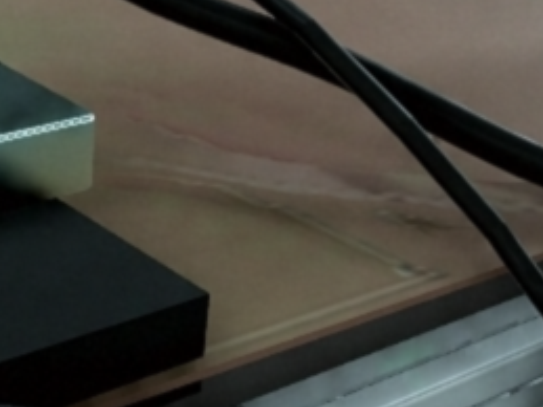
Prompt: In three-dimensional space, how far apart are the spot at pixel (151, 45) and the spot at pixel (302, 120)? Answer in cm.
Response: around 6.7 centimeters

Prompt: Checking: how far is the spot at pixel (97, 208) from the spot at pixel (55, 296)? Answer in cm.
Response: around 7.3 centimeters

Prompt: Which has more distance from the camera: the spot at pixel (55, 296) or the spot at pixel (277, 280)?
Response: the spot at pixel (277, 280)

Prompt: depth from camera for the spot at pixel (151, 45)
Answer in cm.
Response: around 48.8 centimeters

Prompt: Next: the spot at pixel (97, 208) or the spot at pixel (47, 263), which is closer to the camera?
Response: the spot at pixel (47, 263)

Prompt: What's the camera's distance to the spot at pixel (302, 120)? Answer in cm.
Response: around 44.5 centimeters

